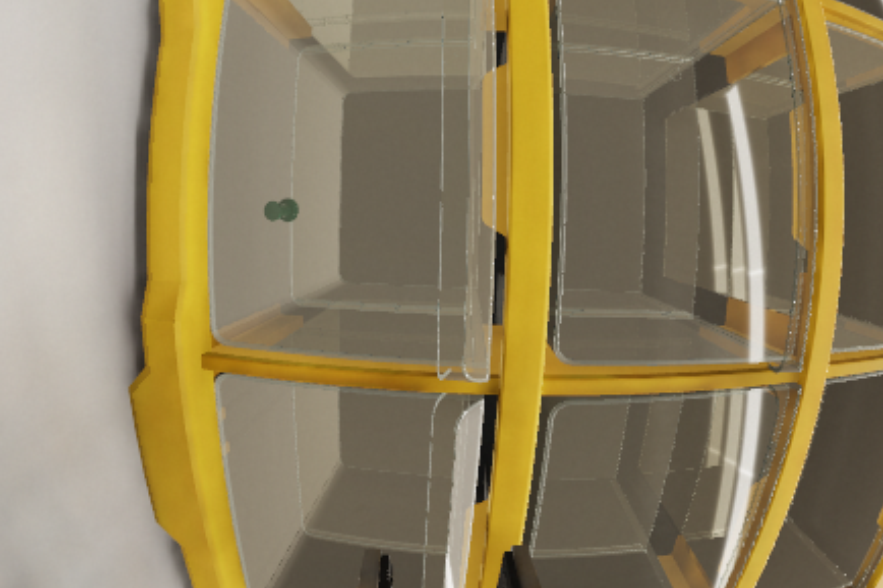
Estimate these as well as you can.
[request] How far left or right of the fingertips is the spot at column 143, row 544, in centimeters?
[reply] left by 9.7
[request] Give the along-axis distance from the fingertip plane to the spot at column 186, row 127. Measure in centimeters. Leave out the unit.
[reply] 3.8
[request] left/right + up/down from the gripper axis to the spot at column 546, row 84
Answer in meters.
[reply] right by 0.024 / up by 0.122
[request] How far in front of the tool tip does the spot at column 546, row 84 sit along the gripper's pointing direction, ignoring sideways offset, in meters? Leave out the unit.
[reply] 0.030
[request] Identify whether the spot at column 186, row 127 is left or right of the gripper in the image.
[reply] left
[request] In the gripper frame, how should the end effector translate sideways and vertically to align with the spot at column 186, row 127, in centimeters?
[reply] left by 7.1 / up by 11.4
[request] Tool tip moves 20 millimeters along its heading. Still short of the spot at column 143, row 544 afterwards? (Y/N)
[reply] N
